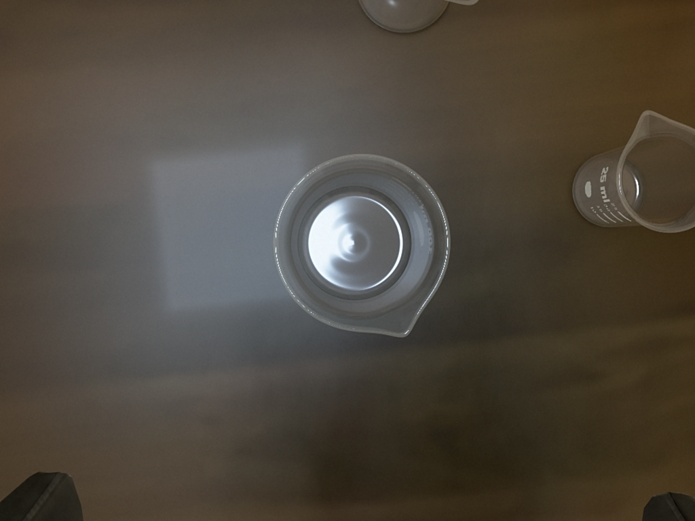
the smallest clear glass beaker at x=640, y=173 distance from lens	31.3 cm
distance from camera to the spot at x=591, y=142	31.6 cm
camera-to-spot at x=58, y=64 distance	30.9 cm
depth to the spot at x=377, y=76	31.3 cm
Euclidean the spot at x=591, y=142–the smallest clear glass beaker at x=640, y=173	2.4 cm
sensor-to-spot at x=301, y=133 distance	31.2 cm
